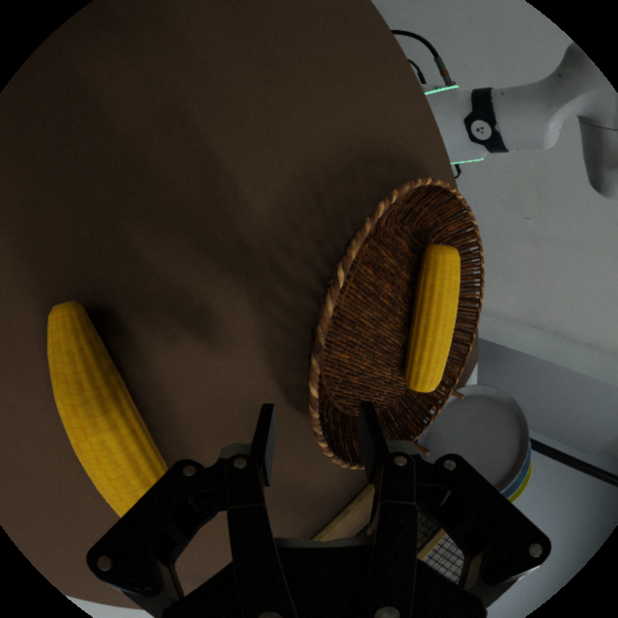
Need depth of the brown wicker basket @ x=367, y=286 from the camera. Use millimetres. 208
what depth is the yellow corn cob @ x=103, y=408 at
Use millimetres. 84
Let me know the depth of point x=344, y=146. Use millimetres. 171
What's the range from the camera to point x=338, y=348, in millimetres? 204
